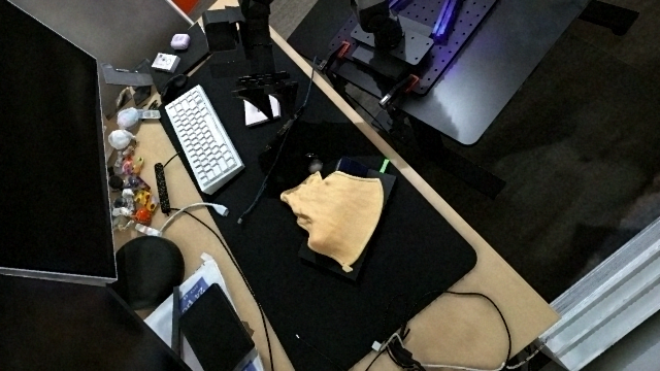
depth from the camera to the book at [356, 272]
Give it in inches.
about 27.5 inches
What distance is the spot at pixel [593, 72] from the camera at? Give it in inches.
about 54.5 inches
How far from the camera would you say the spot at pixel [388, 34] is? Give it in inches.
about 31.1 inches
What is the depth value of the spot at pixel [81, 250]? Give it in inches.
about 30.1 inches
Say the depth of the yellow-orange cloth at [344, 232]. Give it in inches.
about 27.6 inches
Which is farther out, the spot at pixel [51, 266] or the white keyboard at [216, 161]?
the white keyboard at [216, 161]
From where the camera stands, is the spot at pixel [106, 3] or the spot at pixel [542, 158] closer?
the spot at pixel [106, 3]
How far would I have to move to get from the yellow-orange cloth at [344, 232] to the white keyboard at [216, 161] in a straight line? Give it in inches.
about 15.7 inches
